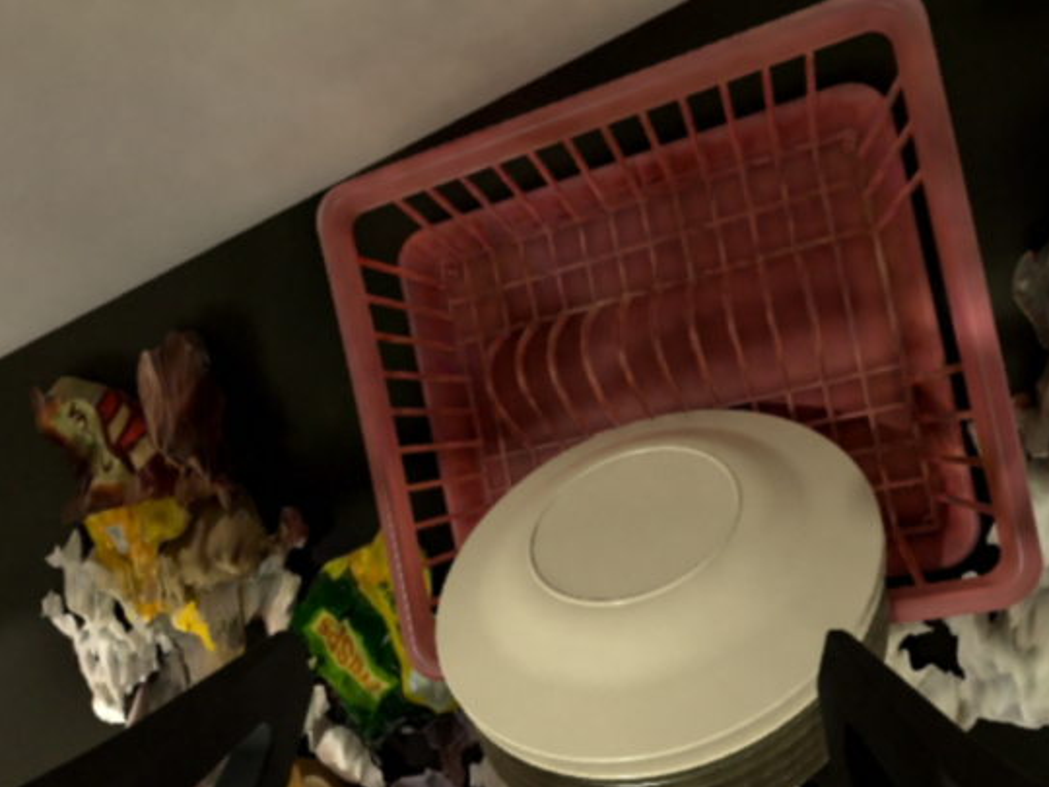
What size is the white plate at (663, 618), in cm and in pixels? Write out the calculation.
Actual size: about 23.7 cm
Edge pixels: (450, 690), (868, 481)
Apparent size = sqrt((868 - 450)^2 + (690 - 481)^2) = 467 px
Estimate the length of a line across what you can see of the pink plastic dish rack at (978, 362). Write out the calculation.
Actual size: about 35.4 cm
Edge pixels: (359, 419), (986, 289)
Apparent size = sqrt((986 - 359)^2 + (419 - 289)^2) = 640 px
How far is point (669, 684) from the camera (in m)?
0.29
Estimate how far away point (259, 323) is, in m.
0.58
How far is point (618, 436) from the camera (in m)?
0.46
